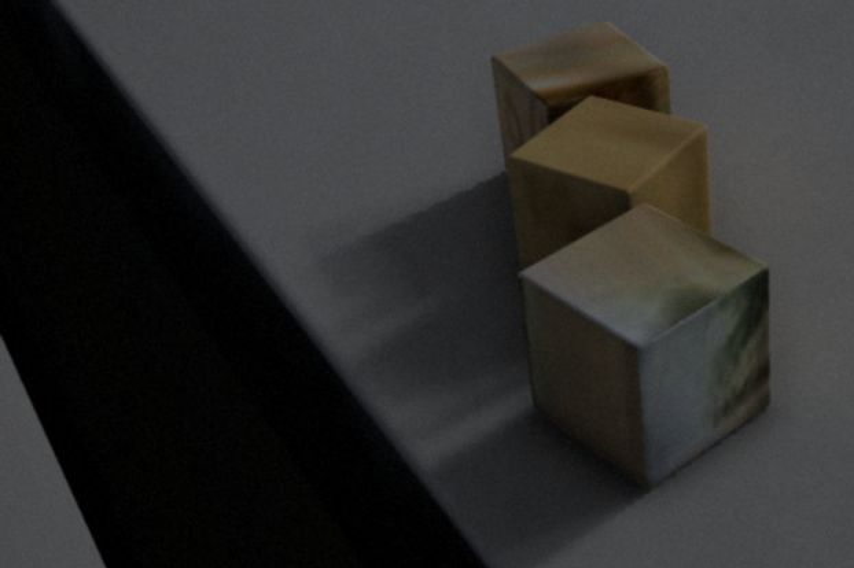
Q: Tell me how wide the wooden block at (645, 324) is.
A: 5.0 centimeters
